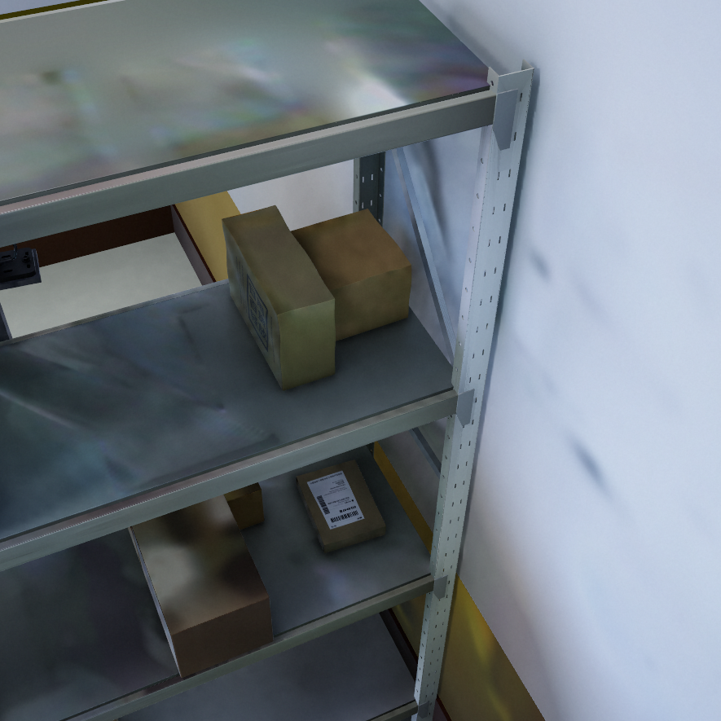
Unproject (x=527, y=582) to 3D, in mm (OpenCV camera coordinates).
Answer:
(283, 376, 1690)

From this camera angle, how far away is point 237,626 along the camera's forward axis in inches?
69.86

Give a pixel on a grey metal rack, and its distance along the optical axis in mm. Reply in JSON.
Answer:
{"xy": [355, 36], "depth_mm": 1275}

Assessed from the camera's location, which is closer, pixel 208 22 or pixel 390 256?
pixel 208 22

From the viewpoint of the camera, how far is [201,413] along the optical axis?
5.039 ft

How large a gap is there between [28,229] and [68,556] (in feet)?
3.634

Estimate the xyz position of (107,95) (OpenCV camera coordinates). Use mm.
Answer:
(-293, -307, 1168)

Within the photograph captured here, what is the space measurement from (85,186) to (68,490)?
21.39 inches

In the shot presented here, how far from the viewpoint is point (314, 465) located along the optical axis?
2.158 meters

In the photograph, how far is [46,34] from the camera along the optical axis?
126.4 cm

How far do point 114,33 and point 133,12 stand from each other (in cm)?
5.8

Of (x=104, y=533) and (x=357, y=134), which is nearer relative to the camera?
(x=357, y=134)

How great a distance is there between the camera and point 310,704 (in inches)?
93.22

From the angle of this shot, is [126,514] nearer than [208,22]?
No

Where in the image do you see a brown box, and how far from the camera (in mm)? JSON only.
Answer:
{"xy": [209, 600], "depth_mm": 1746}

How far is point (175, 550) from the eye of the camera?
1.817m

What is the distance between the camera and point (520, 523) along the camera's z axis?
64.68 inches

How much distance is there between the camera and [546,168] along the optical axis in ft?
4.097

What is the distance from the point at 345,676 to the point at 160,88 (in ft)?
5.435
